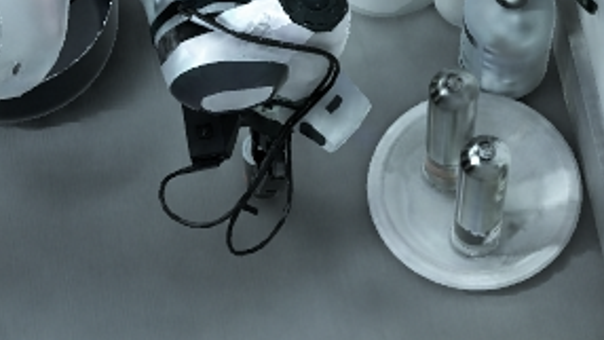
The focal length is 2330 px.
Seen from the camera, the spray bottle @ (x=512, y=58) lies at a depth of 244 cm.
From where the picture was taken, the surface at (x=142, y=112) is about 254 cm away.
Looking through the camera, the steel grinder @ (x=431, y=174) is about 246 cm away.
